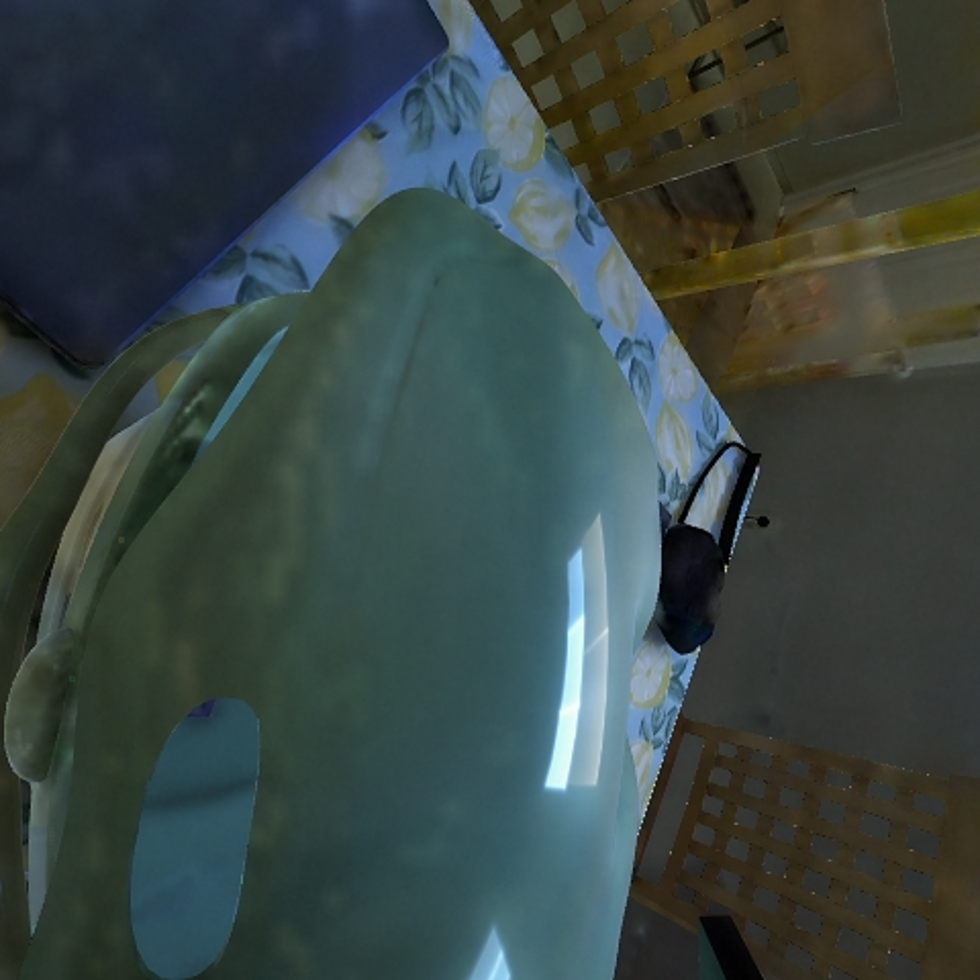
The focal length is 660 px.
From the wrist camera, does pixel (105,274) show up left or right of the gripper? left
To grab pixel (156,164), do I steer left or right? left
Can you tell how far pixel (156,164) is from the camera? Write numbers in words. three hundred fifty-four millimetres
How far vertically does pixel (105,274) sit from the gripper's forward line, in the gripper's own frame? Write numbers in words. two hundred twenty millimetres up
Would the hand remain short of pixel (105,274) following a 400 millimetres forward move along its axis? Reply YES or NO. NO
